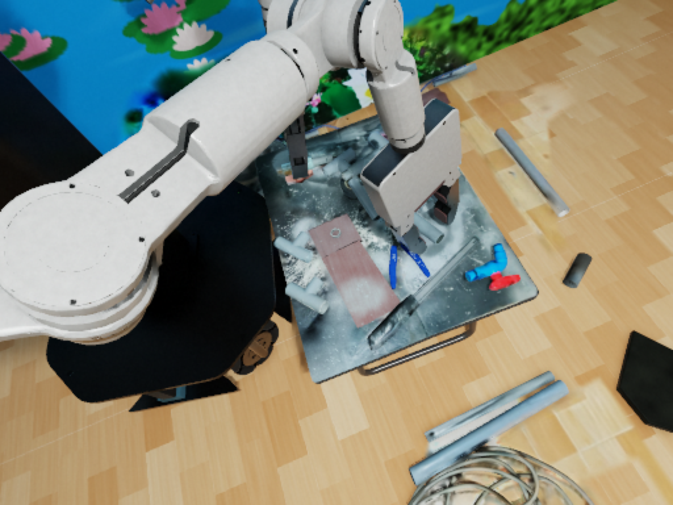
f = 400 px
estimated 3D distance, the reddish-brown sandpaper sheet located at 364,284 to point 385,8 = 49.2 cm
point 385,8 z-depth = 36.6 cm
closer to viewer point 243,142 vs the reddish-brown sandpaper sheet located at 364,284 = point 243,142
